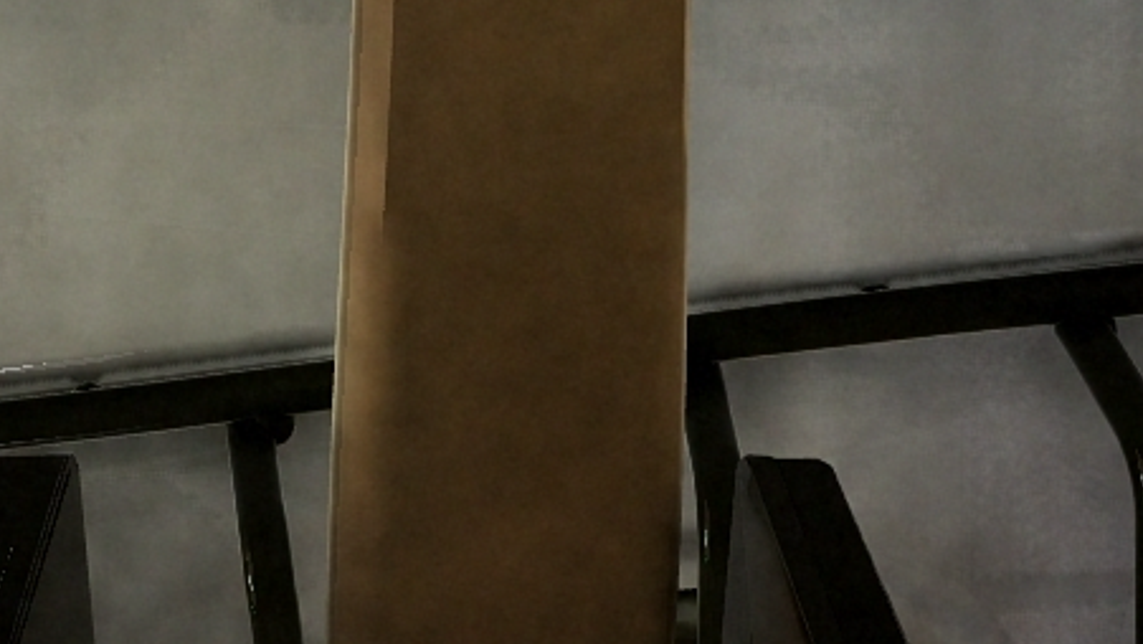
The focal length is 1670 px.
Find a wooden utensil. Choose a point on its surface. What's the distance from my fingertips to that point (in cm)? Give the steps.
Where the fingertips would meet: at (408, 557), depth ≈ 11.9 cm
Wooden utensil: at (454, 414), depth ≈ 10.2 cm
Ahead = object depth − fingertip depth = 10.2 − 11.9 = -1.7 cm
Right of the fingertips ≈ 0.3 cm
Down from the fingertips ≈ -1.3 cm
Total distance = √(ahead² + right² + down²) = √((-1.7)² + 0.3² + (-1.3)²) = 2.2 cm
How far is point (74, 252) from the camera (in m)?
0.231
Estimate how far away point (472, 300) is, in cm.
10.1
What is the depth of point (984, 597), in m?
0.279
